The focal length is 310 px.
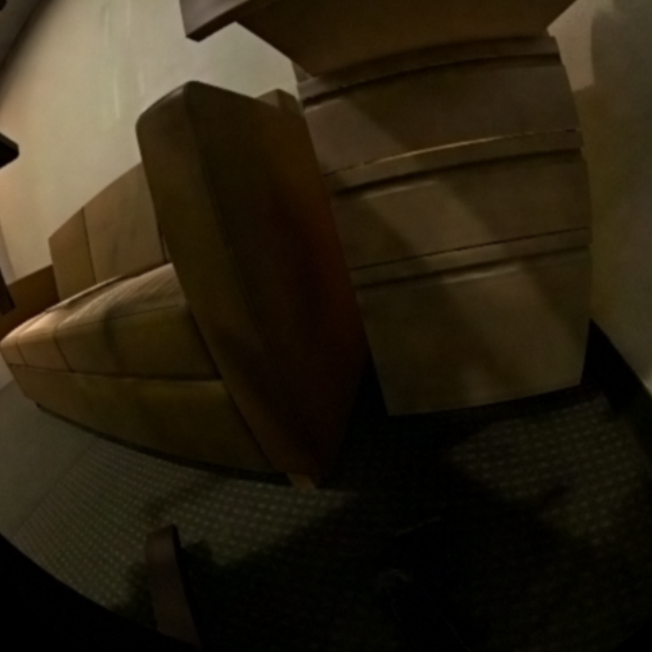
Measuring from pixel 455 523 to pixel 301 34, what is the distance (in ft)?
2.246

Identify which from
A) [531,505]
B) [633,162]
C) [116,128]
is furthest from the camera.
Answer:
[116,128]

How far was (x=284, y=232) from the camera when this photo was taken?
1.503 ft

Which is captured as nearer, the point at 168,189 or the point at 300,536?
the point at 168,189

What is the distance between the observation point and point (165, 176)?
30.9 centimetres

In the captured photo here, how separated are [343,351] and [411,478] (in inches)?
11.55

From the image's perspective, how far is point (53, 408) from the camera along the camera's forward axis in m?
0.965

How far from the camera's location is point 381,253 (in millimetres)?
428

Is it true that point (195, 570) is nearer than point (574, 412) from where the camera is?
Yes

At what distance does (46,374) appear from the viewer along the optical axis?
2.614ft

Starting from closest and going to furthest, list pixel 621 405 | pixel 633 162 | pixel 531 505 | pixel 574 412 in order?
pixel 633 162 → pixel 531 505 → pixel 621 405 → pixel 574 412

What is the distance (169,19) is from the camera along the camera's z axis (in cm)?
72.3

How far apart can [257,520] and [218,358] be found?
0.361 metres

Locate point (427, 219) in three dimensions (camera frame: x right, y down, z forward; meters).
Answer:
(0.137, -0.143, 0.387)

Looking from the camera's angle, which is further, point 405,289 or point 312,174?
point 312,174

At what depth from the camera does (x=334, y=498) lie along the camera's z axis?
1.772 ft

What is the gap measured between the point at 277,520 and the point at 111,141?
1677 mm

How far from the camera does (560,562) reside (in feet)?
0.880

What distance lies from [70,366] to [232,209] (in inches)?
27.41

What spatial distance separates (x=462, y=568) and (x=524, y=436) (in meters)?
0.289

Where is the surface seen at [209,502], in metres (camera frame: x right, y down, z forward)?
(-0.261, 0.401, 0.591)

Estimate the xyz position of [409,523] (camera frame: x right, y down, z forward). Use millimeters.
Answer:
(134, 342, 446)

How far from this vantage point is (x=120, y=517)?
1.853 ft
